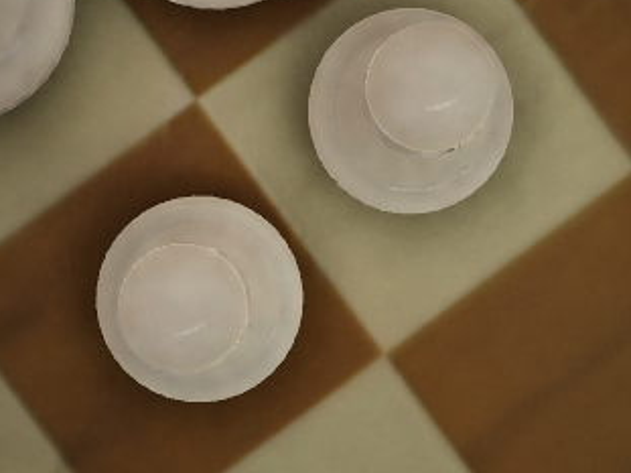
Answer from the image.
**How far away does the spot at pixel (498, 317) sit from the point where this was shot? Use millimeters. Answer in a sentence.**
The spot at pixel (498, 317) sits 113 mm from the camera.

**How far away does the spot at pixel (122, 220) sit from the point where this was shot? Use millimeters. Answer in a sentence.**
The spot at pixel (122, 220) sits 113 mm from the camera.

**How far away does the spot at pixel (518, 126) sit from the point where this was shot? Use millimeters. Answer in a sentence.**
The spot at pixel (518, 126) sits 114 mm from the camera.

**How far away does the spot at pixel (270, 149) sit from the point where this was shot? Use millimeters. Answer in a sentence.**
The spot at pixel (270, 149) sits 113 mm from the camera.

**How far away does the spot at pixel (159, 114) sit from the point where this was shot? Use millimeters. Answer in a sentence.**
The spot at pixel (159, 114) sits 113 mm from the camera.

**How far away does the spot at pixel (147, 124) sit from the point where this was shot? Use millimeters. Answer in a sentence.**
The spot at pixel (147, 124) sits 113 mm from the camera.

